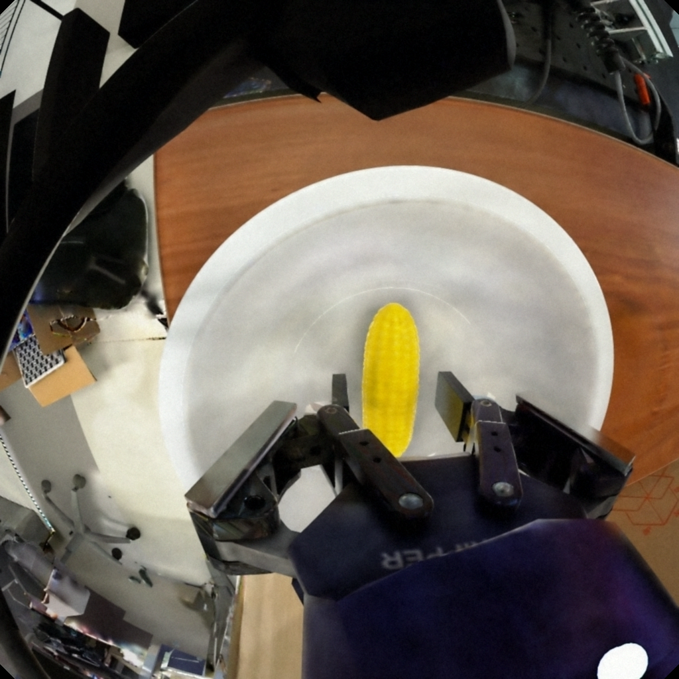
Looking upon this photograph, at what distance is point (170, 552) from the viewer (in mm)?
1306

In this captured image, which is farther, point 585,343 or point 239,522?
point 585,343

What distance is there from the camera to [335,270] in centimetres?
15.1

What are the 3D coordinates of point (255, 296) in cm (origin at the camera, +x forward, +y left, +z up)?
(12.8, 3.4, 1.7)

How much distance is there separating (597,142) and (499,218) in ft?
0.531

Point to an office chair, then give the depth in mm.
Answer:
[63, 579], 736 mm

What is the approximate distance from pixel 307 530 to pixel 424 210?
4.21 inches

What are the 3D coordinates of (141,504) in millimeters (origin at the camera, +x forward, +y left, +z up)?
(1196, 937, -780)

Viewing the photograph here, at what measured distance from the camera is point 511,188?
0.516ft

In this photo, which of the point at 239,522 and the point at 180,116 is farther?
the point at 239,522

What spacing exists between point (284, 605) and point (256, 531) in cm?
22.3

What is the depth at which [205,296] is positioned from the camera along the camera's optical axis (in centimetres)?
10.3

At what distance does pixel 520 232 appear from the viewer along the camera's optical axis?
10.1 centimetres

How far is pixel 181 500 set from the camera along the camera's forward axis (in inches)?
46.49

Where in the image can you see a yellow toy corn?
[399, 406]

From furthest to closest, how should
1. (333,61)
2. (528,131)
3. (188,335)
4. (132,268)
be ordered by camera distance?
(132,268) → (528,131) → (188,335) → (333,61)

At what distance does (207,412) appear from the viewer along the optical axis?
134mm

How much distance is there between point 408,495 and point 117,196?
3.448 feet

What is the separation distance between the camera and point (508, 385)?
17.3 centimetres
